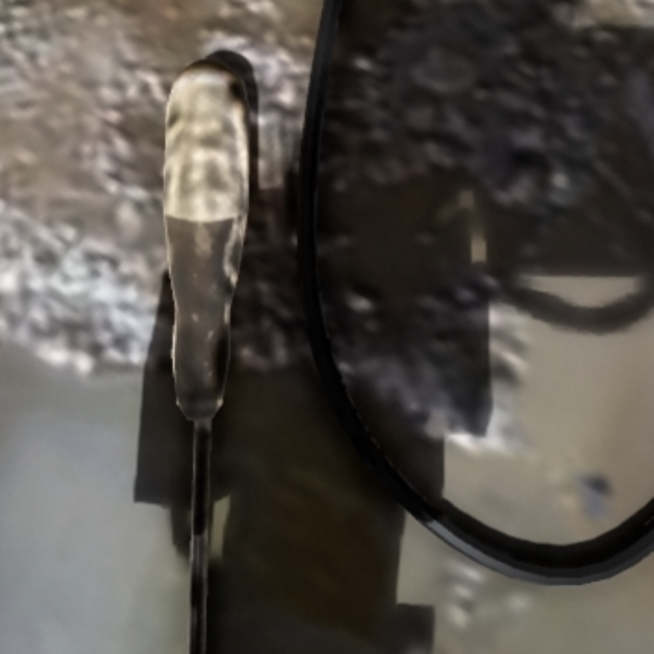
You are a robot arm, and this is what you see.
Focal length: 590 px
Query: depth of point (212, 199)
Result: Somewhere near 6.5 in.
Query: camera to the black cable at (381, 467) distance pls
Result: Close to 7.1 in.
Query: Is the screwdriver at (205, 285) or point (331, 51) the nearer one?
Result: The screwdriver at (205, 285) is the nearer one.
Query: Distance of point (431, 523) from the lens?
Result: Roughly 7.1 in from the viewpoint.
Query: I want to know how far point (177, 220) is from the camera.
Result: I'd estimate 6.5 in.
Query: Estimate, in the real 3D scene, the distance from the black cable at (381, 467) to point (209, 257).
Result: Straight line: 3.1 in.
